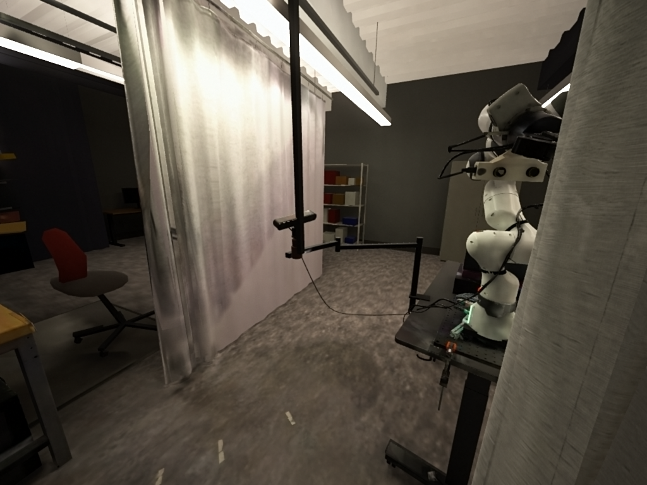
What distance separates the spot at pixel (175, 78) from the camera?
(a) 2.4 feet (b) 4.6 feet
b
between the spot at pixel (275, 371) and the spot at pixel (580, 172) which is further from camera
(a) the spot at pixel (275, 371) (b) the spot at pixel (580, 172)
a
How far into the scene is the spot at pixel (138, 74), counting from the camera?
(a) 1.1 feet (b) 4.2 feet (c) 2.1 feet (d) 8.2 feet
b
